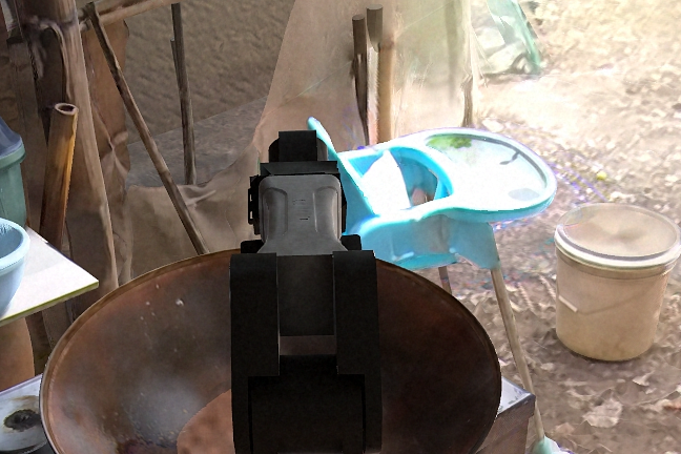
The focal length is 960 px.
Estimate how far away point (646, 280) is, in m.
2.38
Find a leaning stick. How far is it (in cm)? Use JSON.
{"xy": [180, 210], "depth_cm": 184.1}
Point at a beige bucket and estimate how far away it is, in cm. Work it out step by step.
Position in the image: (600, 251)
Edges: (617, 203), (617, 360)
Span in the image = 360 - 203 = 157 px
Actual span ≈ 42.8 cm
Distance = focal length × actual span / span in the image = 960 × 42.8 / 157 = 261.7 cm
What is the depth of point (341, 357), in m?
0.57
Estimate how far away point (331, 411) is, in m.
0.57
